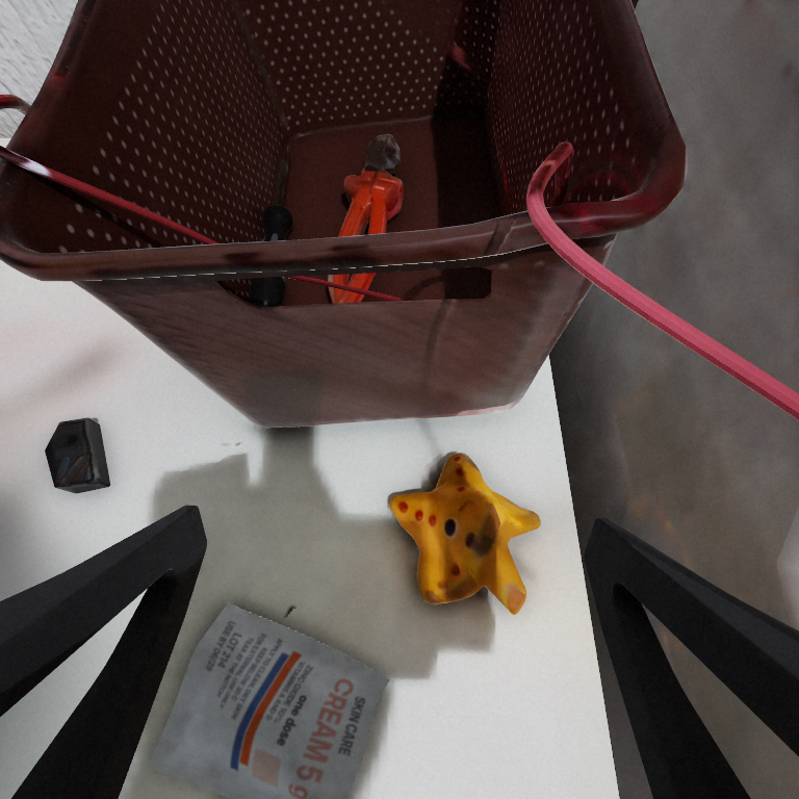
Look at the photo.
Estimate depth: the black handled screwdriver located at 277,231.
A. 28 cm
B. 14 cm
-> A
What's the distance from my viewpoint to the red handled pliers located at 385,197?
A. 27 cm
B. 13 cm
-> A
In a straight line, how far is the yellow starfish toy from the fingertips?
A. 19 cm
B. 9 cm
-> B
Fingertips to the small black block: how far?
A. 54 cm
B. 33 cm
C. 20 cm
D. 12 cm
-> C
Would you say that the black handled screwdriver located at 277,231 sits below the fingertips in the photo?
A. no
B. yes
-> A
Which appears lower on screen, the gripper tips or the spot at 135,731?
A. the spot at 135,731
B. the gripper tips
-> A
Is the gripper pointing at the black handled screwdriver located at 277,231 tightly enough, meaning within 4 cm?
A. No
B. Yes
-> A
